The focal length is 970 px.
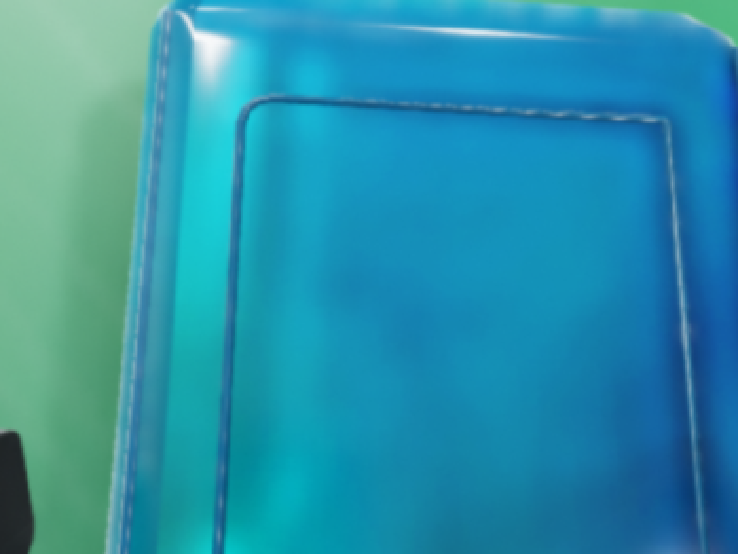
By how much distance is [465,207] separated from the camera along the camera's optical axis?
0.131 m

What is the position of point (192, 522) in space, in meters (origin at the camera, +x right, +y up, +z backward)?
(-0.021, -0.029, -0.116)

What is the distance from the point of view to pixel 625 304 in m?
0.129

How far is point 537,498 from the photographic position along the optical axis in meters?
0.120

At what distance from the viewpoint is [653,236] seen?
0.132 meters

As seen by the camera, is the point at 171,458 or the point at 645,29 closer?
the point at 171,458

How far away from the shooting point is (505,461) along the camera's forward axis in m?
0.121

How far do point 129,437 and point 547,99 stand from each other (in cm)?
7.2

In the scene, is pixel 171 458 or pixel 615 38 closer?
pixel 171 458

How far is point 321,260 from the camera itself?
0.418ft

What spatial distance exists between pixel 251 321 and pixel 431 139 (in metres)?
0.035

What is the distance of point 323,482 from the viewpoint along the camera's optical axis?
119mm

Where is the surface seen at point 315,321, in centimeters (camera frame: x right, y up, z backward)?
(-0.7, -0.6, -12.5)

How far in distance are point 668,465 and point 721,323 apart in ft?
0.069

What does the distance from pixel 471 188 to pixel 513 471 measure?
0.125 feet

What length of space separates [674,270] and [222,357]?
0.202 ft

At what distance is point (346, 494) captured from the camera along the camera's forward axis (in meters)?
0.119

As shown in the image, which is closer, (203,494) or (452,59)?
(203,494)

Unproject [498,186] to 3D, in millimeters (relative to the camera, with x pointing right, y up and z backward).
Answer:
(18, 12, -133)

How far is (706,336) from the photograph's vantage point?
0.422ft

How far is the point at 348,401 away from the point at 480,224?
0.098 feet
